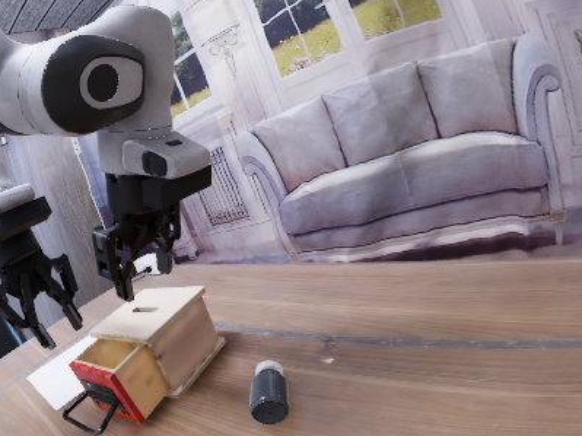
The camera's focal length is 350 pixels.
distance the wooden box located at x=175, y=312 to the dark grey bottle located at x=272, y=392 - 19.4 cm
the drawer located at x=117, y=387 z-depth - 36.8 cm
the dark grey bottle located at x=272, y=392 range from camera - 35.8 cm
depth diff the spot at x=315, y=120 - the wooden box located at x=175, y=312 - 19.8 cm
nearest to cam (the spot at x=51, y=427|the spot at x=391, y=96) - The spot at x=51, y=427
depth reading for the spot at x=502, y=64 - 48.9 cm
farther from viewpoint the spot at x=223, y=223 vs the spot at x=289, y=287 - The spot at x=223, y=223
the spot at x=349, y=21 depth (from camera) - 55.6 cm
